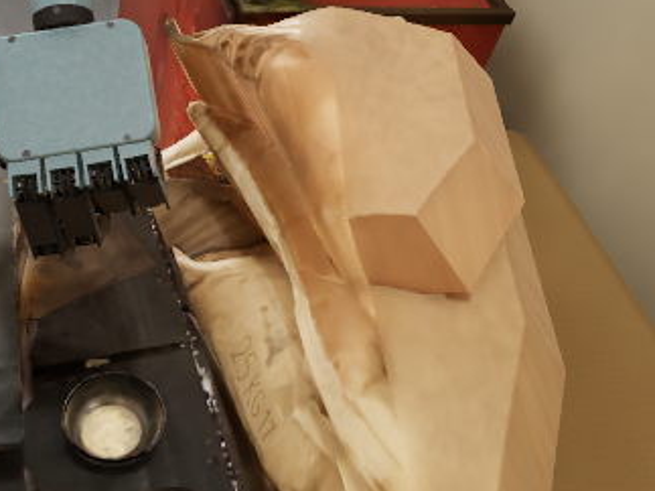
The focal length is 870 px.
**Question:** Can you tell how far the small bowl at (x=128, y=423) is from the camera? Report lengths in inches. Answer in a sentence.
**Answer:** I'd say 36.1 inches.

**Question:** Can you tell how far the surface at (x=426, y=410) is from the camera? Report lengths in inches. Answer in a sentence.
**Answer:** I'd say 33.0 inches.

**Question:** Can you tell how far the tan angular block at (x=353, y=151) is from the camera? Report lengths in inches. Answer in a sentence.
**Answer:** I'd say 34.2 inches.

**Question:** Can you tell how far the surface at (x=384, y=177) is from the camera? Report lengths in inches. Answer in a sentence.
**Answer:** I'd say 33.6 inches.

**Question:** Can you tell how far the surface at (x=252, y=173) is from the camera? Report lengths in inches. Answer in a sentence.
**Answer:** I'd say 40.9 inches.

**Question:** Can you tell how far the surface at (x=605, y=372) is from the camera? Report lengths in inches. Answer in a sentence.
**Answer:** I'd say 49.8 inches.

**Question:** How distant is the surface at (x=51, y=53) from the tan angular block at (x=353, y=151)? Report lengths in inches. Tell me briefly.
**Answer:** Somewhere around 13.9 inches.

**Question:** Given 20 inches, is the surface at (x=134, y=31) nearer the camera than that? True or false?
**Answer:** False.

